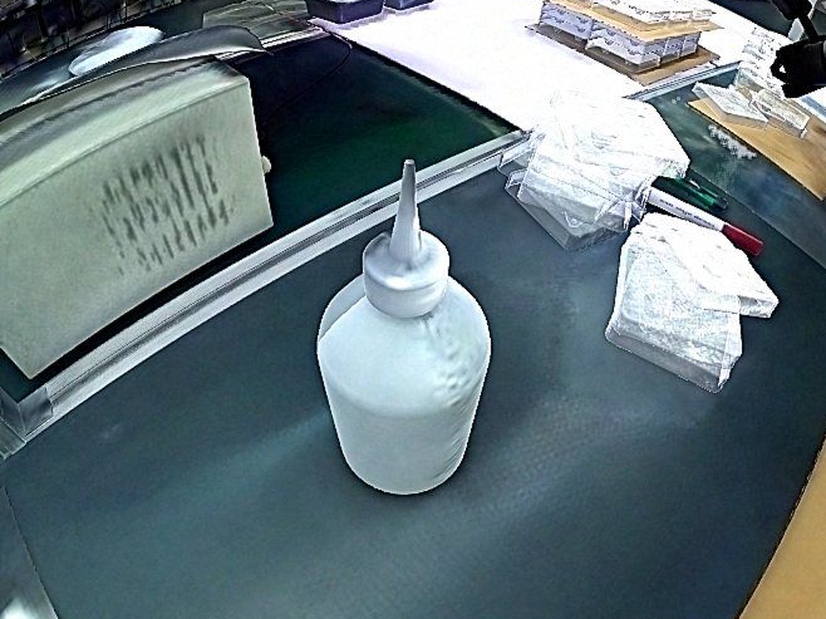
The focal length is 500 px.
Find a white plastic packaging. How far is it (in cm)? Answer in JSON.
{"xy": [740, 288], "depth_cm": 35.4}
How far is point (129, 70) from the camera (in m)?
0.29
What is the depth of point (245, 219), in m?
0.36
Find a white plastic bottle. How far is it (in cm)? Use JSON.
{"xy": [429, 394], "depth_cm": 19.3}
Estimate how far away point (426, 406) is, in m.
0.19
